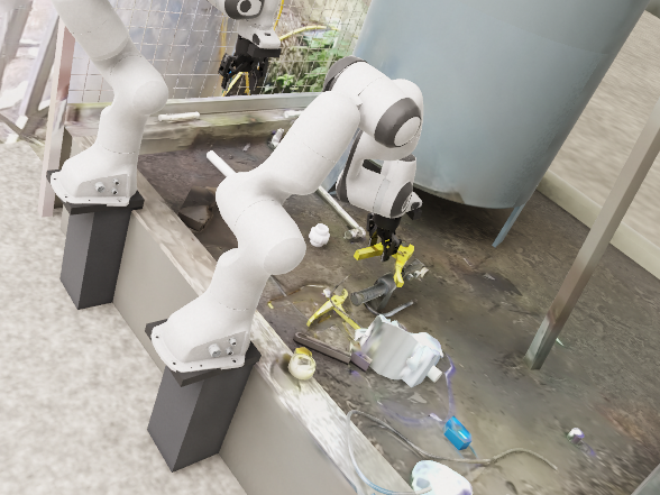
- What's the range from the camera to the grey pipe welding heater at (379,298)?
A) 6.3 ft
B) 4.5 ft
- A)
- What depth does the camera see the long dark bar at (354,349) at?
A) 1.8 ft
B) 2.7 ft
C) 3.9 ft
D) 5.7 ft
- D)
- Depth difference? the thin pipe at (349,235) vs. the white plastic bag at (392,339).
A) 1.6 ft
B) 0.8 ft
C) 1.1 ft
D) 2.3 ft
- A)
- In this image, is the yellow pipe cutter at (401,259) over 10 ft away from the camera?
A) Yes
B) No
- B)
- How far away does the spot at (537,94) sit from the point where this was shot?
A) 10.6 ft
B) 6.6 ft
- B)
